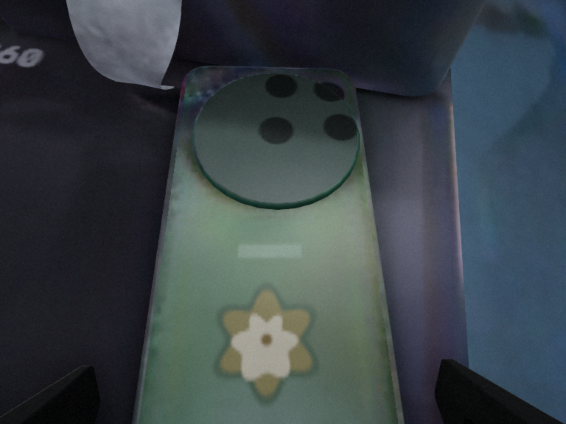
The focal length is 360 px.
deeper of the green slab @ x=256, y=321 and the spot at x=329, y=55: the spot at x=329, y=55
depth difference (the spot at x=346, y=55 farther than the spot at x=310, y=196): 1.2 inches
point-to-point distance the spot at x=310, y=196–the green slab @ x=256, y=321: 1.8 inches
dist the spot at x=455, y=24 to the spot at x=301, y=150: 3.0 inches
